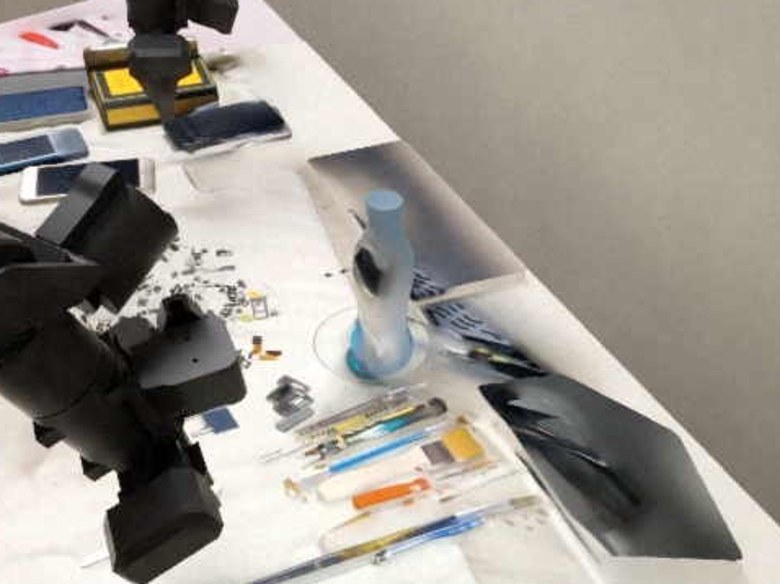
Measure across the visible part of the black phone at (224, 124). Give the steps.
Physical size ≈ 14.1 cm
Edges: (169, 137), (277, 112)
Apparent size = sqrt((277 - 169)^2 + (137 - 112)^2) = 111 px
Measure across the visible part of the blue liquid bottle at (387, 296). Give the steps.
Physical size ≈ 4.7 cm
Edges: (356, 296), (409, 297)
Apparent size = sqrt((409 - 356)^2 + (297 - 296)^2) = 53 px
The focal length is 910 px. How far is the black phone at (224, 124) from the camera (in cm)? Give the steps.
Depth = focal length * physical size / apparent size = 910 * 14.1 / 111 = 115.6 cm
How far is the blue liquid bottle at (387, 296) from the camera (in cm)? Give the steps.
Depth = focal length * physical size / apparent size = 910 * 4.7 / 53 = 80.7 cm
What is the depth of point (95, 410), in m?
0.502
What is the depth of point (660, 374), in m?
1.115
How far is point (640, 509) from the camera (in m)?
0.705
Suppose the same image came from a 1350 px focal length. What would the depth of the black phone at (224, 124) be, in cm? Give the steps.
Depth = focal length * physical size / apparent size = 1350 * 14.1 / 111 = 171.5 cm
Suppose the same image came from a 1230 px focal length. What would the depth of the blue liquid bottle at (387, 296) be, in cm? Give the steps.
Depth = focal length * physical size / apparent size = 1230 * 4.7 / 53 = 109.1 cm
